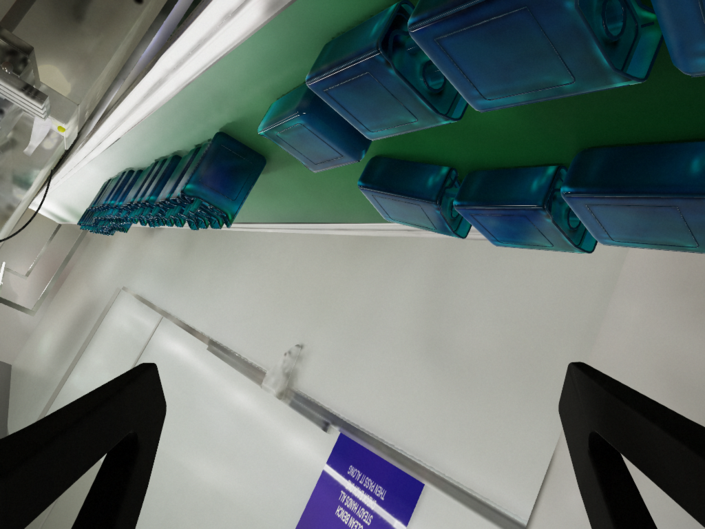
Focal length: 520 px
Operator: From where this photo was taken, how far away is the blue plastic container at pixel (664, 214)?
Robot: about 38.8 cm
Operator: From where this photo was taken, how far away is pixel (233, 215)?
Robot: about 79.8 cm
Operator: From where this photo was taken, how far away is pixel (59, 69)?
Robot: about 107.0 cm
